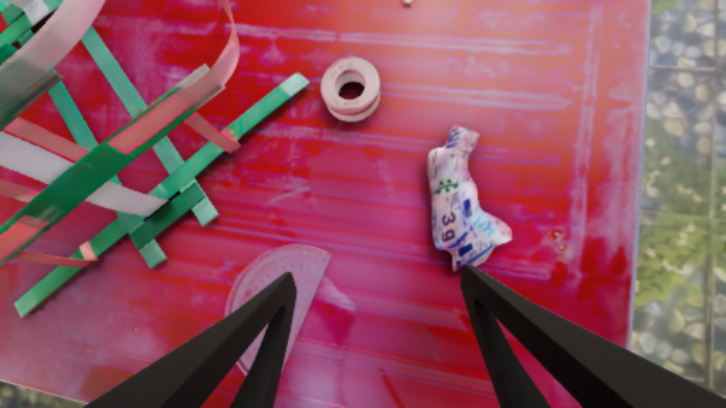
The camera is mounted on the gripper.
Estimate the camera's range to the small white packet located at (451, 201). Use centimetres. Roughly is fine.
14 cm
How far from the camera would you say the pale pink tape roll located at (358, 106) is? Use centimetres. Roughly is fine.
16 cm
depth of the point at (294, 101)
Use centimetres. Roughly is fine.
18 cm
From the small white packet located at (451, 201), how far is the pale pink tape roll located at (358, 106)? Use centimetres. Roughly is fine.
9 cm
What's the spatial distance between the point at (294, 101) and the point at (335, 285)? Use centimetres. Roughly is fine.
14 cm
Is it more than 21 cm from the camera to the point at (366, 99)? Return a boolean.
false
